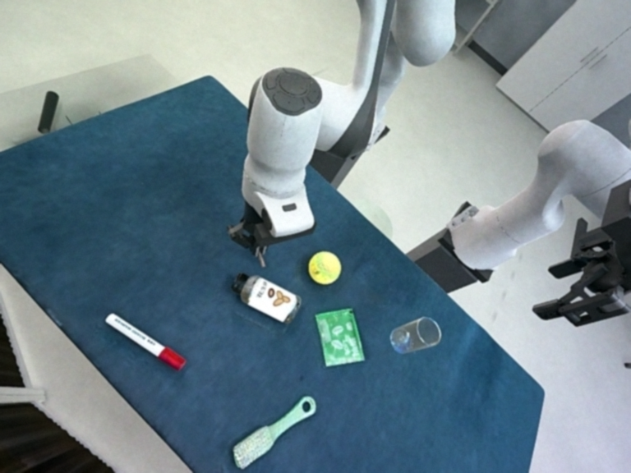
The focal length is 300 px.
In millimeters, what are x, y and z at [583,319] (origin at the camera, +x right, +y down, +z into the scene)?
(319, 99, 359)

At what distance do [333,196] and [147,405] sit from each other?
1.882 ft

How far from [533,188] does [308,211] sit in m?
0.529

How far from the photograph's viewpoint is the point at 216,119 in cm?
76.1

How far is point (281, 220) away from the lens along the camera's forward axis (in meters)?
0.414

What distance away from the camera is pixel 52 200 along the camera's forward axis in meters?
0.544

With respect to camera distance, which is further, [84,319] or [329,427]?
[329,427]

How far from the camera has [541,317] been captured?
1.349 feet

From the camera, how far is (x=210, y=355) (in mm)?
524

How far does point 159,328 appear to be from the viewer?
51.4cm

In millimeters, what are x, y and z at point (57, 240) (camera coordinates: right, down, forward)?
(-444, 6, 520)

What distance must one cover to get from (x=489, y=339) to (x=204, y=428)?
67.2 cm

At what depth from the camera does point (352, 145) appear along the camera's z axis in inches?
17.11

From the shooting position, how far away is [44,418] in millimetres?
856

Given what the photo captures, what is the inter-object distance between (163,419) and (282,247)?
364 mm

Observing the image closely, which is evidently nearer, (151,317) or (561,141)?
(151,317)

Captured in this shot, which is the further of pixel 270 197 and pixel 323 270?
pixel 323 270
